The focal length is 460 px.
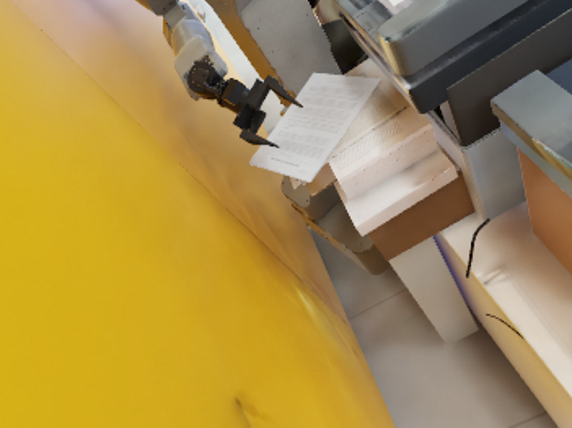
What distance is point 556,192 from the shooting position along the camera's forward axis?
77.3cm

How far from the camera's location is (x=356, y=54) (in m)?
2.027

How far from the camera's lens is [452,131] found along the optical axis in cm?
91.6

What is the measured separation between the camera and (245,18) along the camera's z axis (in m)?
1.195

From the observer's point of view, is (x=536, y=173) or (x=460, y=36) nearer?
(x=460, y=36)

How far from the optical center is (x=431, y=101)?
80.9cm

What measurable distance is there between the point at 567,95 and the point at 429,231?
1.600 feet

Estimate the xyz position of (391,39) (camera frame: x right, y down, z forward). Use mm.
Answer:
(161, -262, 731)

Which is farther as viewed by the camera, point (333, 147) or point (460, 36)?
point (333, 147)

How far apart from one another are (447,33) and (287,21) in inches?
24.54

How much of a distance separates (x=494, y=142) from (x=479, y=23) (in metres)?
0.253

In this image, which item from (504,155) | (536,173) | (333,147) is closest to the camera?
(536,173)

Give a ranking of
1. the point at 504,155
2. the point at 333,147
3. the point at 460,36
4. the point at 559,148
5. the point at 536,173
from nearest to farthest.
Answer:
the point at 559,148
the point at 460,36
the point at 536,173
the point at 504,155
the point at 333,147

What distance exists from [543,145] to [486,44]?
0.653 ft

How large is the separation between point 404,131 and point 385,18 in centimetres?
23.0

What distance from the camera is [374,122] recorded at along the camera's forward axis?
1024mm

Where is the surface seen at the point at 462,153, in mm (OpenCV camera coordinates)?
(344, -114, 927)

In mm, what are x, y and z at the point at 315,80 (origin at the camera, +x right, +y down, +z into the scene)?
(75, -335, 1205)

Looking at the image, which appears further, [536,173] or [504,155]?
[504,155]

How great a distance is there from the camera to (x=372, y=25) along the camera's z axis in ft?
2.765

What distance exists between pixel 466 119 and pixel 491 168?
0.163 metres

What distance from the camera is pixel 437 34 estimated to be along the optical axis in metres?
0.738

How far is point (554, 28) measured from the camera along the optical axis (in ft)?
2.549
